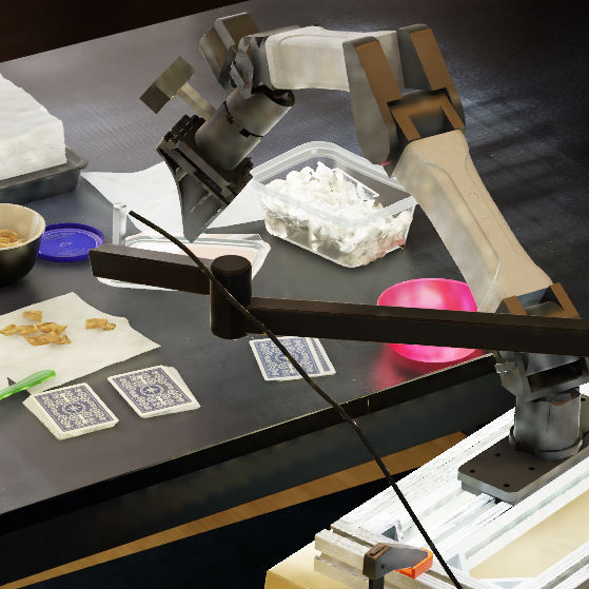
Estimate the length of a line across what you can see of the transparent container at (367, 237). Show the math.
Physical span ~ 18.9 cm
Edges: (255, 167), (406, 235)
Apparent span = sqrt((406 - 255)**2 + (235 - 167)**2) = 166 px
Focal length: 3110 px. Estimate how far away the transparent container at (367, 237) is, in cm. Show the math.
Distance = focal length * physical span / apparent span = 3110 * 18.9 / 166 = 354.1 cm
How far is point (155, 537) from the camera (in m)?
4.332
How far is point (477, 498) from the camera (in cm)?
294.9
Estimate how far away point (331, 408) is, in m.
3.160
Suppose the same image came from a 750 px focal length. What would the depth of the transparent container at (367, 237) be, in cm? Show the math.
Distance = focal length * physical span / apparent span = 750 * 18.9 / 166 = 85.4 cm
